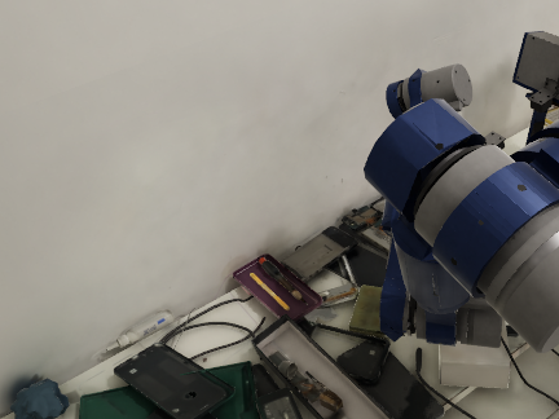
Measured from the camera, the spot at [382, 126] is 1212 mm away.
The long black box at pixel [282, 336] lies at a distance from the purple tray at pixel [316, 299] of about 83 mm.
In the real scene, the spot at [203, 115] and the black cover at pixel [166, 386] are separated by 378 mm, point to point.
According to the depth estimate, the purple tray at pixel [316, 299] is 1090 mm from the camera.
